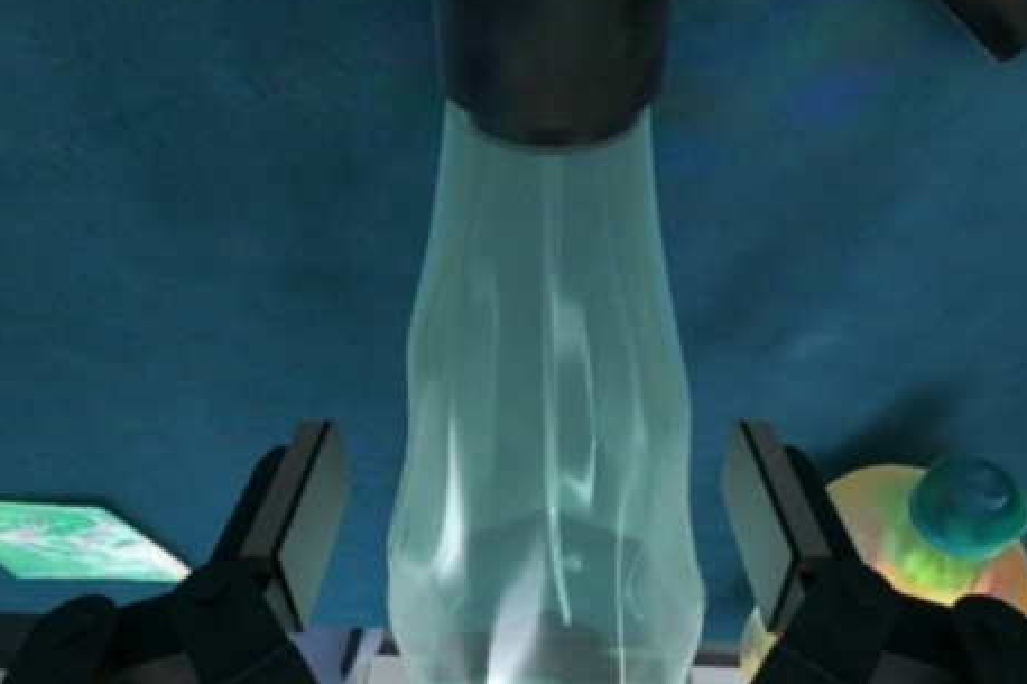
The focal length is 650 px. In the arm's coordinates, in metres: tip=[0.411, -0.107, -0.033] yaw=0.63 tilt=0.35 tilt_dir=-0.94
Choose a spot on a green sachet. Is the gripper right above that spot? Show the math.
Green sachet: pixel (5, 525)
Going straight down, the gripper lands at: (535, 339)
Offset right in the image ≈ -0.219 m
Offset up in the image ≈ -0.129 m
Image right, in the arm's axes = (cos(yaw), sin(yaw)) = (cos(0.63), sin(0.63)) = (0.808, 0.589)
Image up, in the arm's axes = (-sin(yaw), cos(yaw)) = (-0.589, 0.808)
Move = offset right · image right + offset up · image up = -0.219 · (0.808, 0.589) + (-0.129) · (-0.589, 0.808) = (-0.101, -0.233) m
Target = tip + move = (0.411, -0.107) + (-0.101, -0.233) = (0.310, -0.340) m
Distance to move = √((-0.101)² + (-0.233)²) = 0.254 m
Lined up (within 0.02 m)? 0.254 ≥ 0.02, so no
